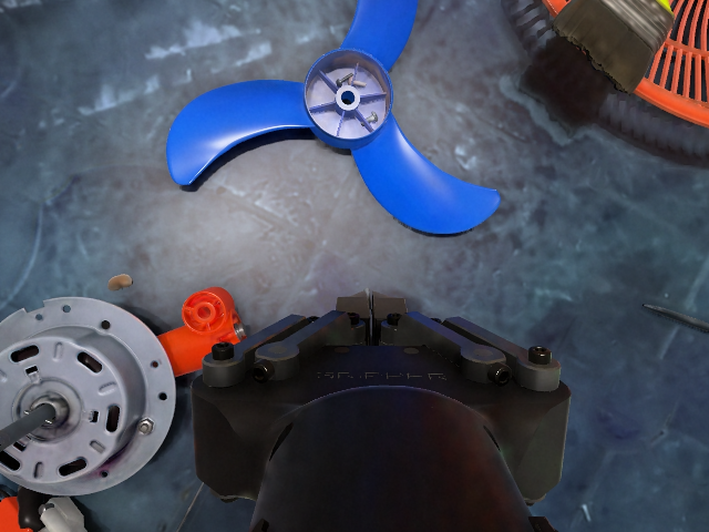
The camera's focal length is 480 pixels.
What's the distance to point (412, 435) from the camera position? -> 3.0 inches from the camera.
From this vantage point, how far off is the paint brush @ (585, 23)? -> Somewhere near 9.0 inches.
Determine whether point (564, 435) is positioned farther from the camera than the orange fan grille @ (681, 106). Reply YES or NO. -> NO
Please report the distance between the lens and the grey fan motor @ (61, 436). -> Depth: 8.6 inches.
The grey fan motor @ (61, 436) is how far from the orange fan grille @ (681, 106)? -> 13.5 inches
